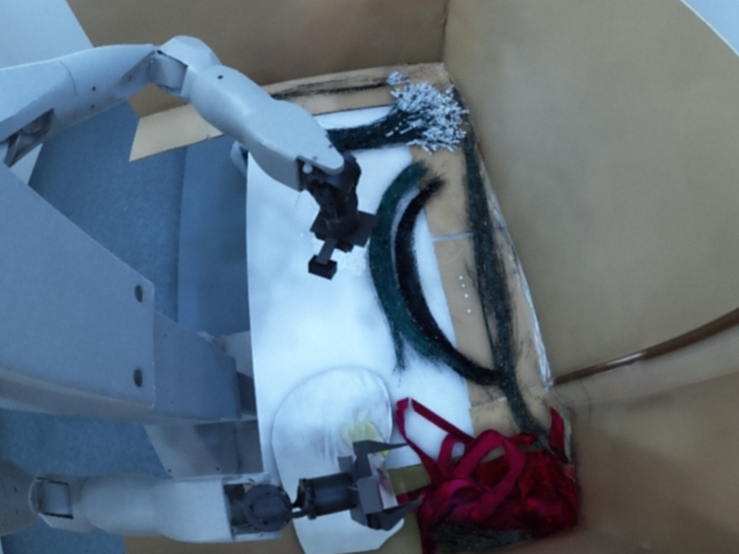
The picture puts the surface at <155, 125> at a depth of 103.3 centimetres.
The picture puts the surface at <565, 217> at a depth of 55.2 centimetres.
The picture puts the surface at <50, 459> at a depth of 132.8 centimetres.
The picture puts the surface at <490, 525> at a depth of 56.3 centimetres.
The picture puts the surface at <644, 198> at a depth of 36.5 centimetres.
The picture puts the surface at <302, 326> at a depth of 75.4 centimetres.
